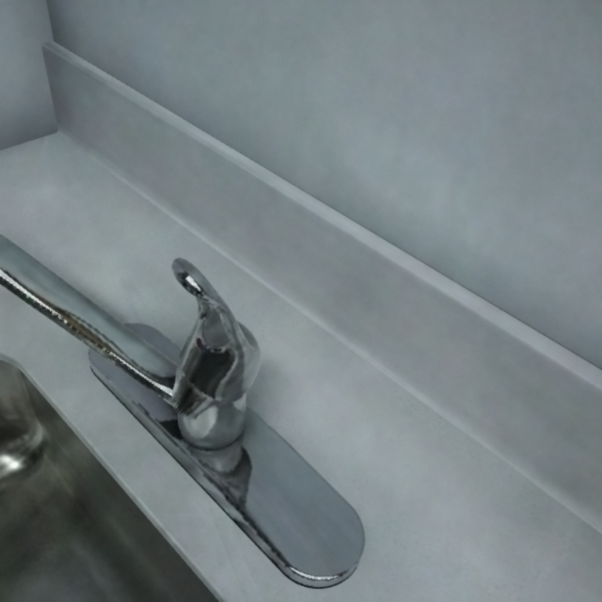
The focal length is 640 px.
- Compute the depth of the tap lever at (219, 340) in camera coordinates. (Unit: cm) Roughly is fine. Say it as you would aloud.
- Thirty-five centimetres.
- From where this photo was taken, how far away is the tap spout at (101, 323)? (Unit: cm) Roughly is fine. Say it as you would aloud.
- Thirty-nine centimetres.
- Depth of the faucet at (277, 504) from the viewer? (Unit: cm) Roughly is fine. Say it as you would aloud.
- Thirty-nine centimetres.
- Pixel (38, 58): less than 120 centimetres from camera? Answer yes or no.
- Yes.
- From where this photo was taken, how far away is pixel (536, 182)? (Unit: cm) Roughly is fine. Say it as you would aloud.
- Thirty-five centimetres.
- What's the z-distance of pixel (583, 87) from the camera? (Unit: cm) Roughly is fine. Say it as you would aloud.
- Thirty-one centimetres.
